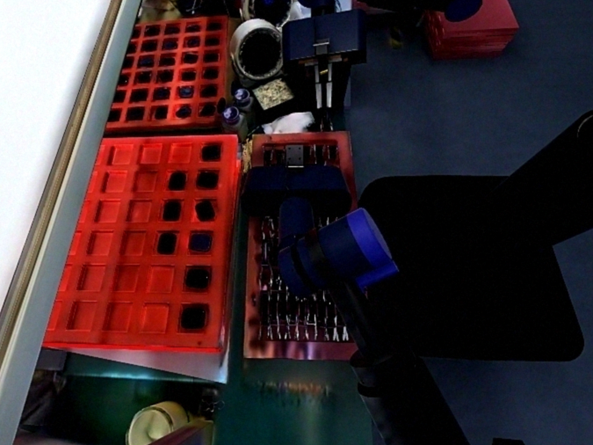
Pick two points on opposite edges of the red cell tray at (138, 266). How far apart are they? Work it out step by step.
True span ≈ 44.0 cm
Edges: (133, 345), (148, 137)
Span in pixels = √((148 - 133)² + (345 - 137)²) = 209 px
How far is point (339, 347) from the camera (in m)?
0.564
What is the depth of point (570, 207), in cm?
54.2
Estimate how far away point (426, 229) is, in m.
1.058
